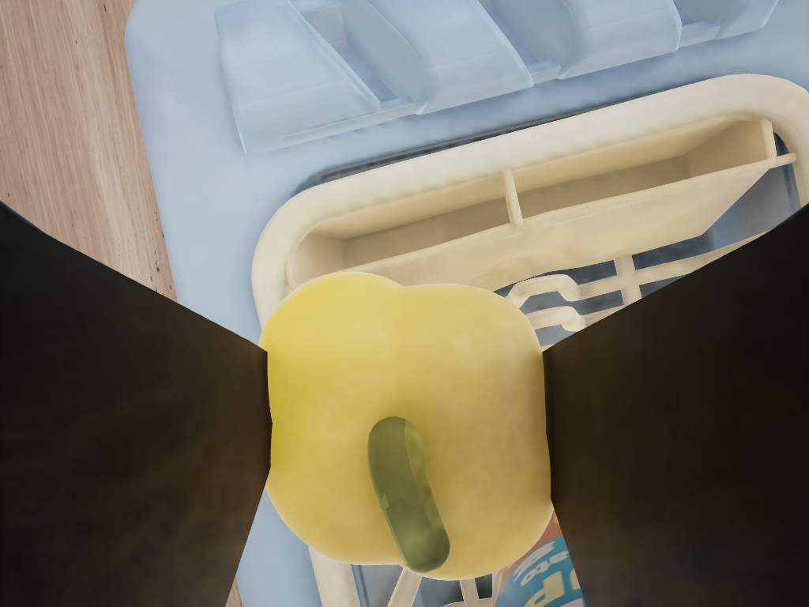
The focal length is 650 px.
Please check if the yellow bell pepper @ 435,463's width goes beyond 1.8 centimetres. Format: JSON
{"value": true}
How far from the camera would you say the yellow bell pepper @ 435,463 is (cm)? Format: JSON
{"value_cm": 9.0}
